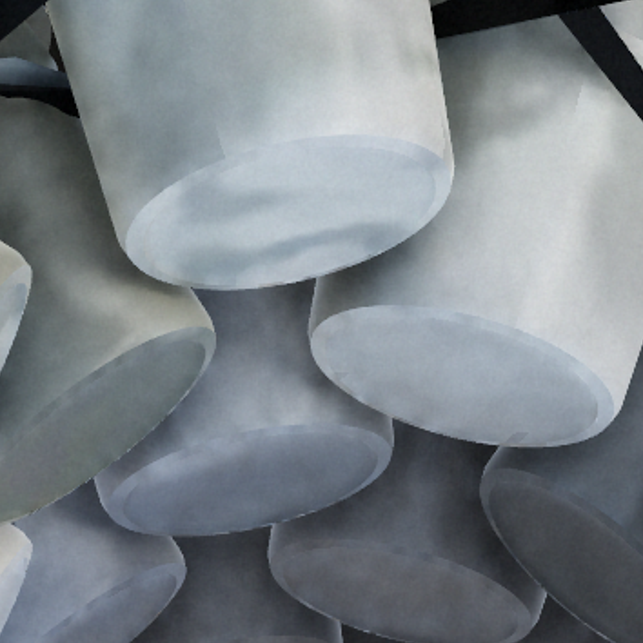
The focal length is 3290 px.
I need to know: is the spot at pixel (415, 40) nearer the camera than the spot at pixel (104, 589) is? Reply YES or NO.
YES

Please tell me the depth of the coffee pod carousel @ (2, 13) as seen from the camera. (in m) Just the number.
0.347

Distance of the spot at pixel (13, 484) from the lens? (in m) Just the number.
0.371

Camera distance of the spot at pixel (148, 33)? (in m) Just the number.
0.340

Looking at this photo, what's the depth of the spot at pixel (340, 39)? (in m) Just the number.
0.338

Taking depth into account, what's the distance between the coffee pod carousel @ (2, 13) and the spot at pixel (340, 39)? (in m) Just the number.
0.037

